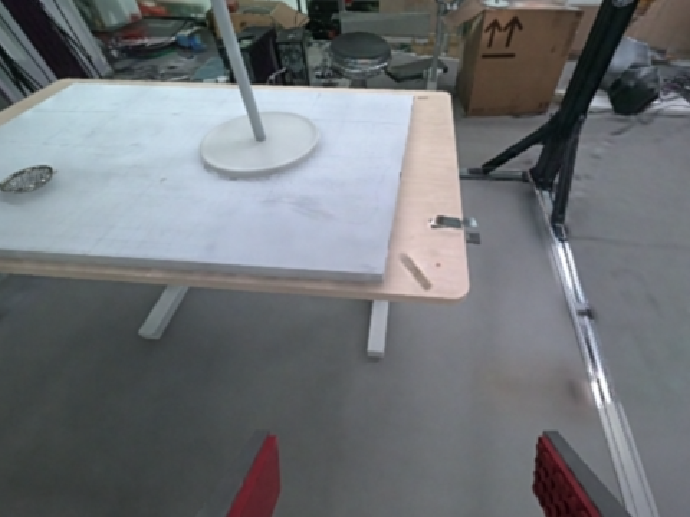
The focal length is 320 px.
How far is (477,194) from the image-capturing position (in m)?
1.41

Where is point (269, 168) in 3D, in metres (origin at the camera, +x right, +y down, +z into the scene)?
(-0.115, -0.144, 0.541)

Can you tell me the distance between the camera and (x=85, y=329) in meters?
1.16

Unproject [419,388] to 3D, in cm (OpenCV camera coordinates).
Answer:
(21.8, 37.1, 90.1)

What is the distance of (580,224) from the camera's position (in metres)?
1.23

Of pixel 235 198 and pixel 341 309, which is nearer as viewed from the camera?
pixel 235 198

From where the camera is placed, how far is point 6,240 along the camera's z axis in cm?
49.9

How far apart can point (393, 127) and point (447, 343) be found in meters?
0.67

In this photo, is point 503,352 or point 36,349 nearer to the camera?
point 503,352

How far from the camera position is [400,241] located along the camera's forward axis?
45.5cm

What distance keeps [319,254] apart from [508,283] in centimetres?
91.3

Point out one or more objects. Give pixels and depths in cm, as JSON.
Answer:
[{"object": "white board", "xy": [342, 221], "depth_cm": 46.2}, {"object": "stool", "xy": [361, 45], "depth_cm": 149.9}, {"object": "white stand", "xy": [265, 141], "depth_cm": 60.3}]

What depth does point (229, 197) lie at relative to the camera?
521 millimetres

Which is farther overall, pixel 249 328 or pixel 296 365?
pixel 249 328

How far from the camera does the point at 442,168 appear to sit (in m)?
0.56

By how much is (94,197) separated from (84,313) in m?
0.86

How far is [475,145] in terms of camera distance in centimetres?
167.2

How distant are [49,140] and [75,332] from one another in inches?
28.79
